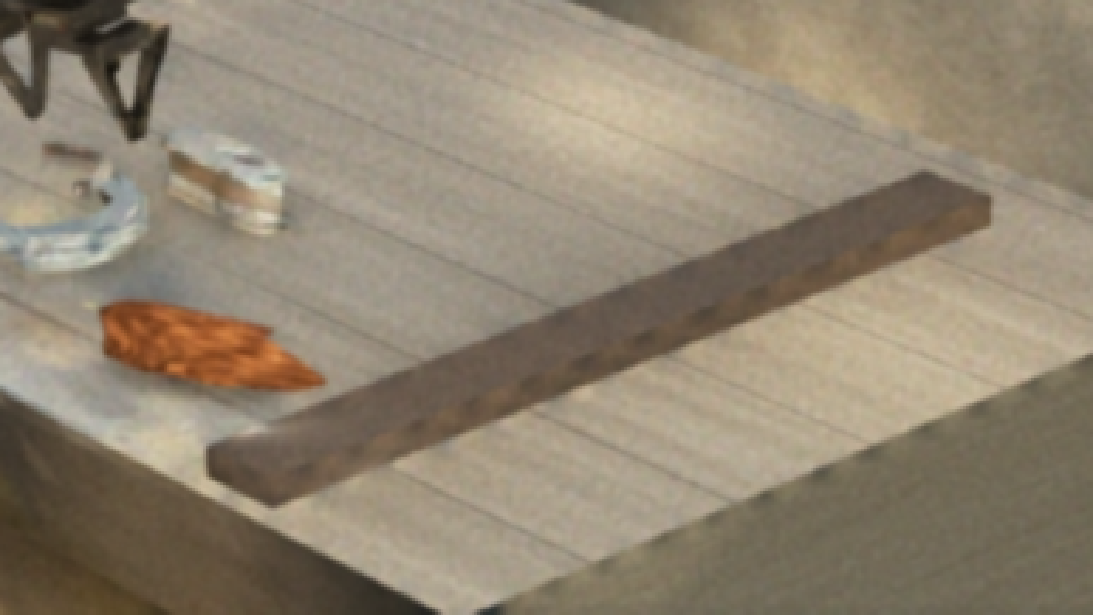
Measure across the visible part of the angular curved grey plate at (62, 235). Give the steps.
True size ≈ 10.1 cm
Endpoints: (11, 257), (146, 201)
Size in pixels = √((146 − 11)² + (257 − 201)²) = 146 px
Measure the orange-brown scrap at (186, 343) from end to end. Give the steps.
True size ≈ 13.3 cm
Endpoints: (101, 327), (310, 367)
Size in pixels = √((310 − 101)² + (367 − 327)²) = 213 px
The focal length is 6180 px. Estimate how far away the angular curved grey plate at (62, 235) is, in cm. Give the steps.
Depth = focal length × true size / size in pixels = 6180 × 10.1 / 146 = 427.5 cm
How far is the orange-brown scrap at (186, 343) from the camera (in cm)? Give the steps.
Depth = focal length × true size / size in pixels = 6180 × 13.3 / 213 = 385.9 cm
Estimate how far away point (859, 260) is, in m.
3.988
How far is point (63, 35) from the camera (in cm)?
391.6
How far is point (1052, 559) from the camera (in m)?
4.022
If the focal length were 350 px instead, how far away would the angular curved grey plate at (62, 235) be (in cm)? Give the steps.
Depth = focal length × true size / size in pixels = 350 × 10.1 / 146 = 24.2 cm
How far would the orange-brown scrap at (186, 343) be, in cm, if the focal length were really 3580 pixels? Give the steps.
Depth = focal length × true size / size in pixels = 3580 × 13.3 / 213 = 223.5 cm
